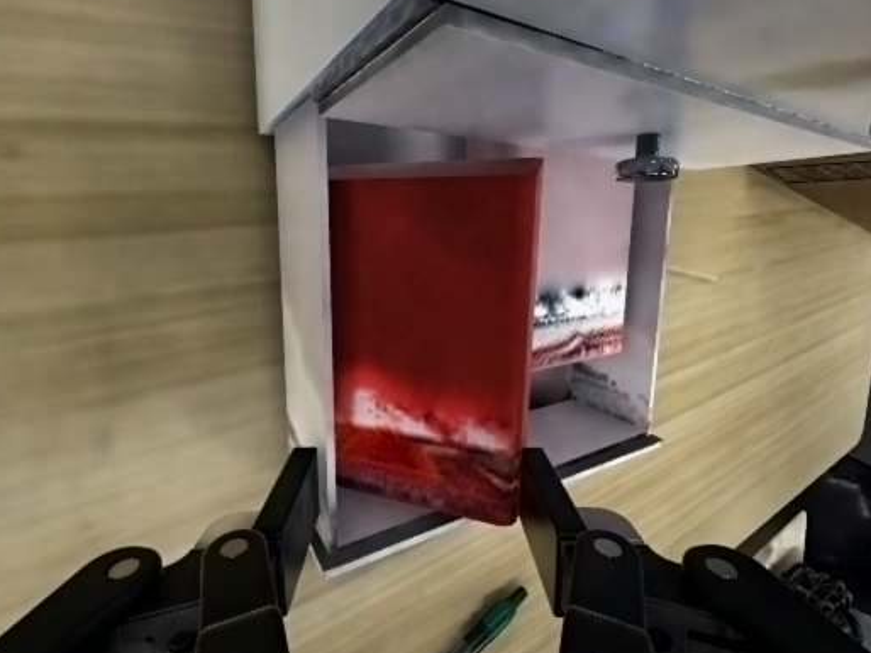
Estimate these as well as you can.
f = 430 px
In the comparison of the spot at pixel <114, 214> and the spot at pixel <190, 421>, the gripper's nearest is the spot at pixel <190, 421>.
In the gripper's forward direction, the gap from the tips to the spot at pixel <146, 141> measures 1 cm.
Before approaching the spot at pixel <146, 141>, the arm must first move 8 cm to the left and 10 cm up.
